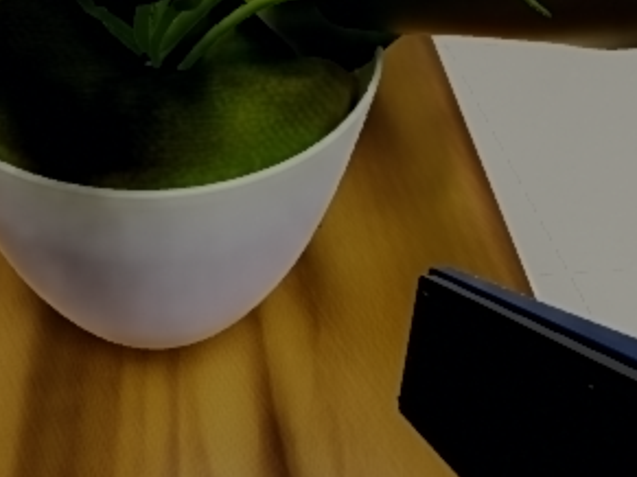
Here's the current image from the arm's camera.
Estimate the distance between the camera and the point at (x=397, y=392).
Somewhere near 16.8 centimetres.
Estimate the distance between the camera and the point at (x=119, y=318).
Somewhere near 11.0 centimetres.
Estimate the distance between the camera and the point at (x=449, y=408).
Somewhere near 8.0 centimetres.
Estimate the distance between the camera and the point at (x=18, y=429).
Somewhere near 12.6 centimetres.
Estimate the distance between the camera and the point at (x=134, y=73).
Somewhere near 11.2 centimetres.
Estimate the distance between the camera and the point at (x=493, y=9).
Somewhere near 9.8 centimetres.
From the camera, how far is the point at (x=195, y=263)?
Around 9.8 centimetres.
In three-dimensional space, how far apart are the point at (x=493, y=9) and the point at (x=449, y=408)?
My estimate is 6.1 centimetres.
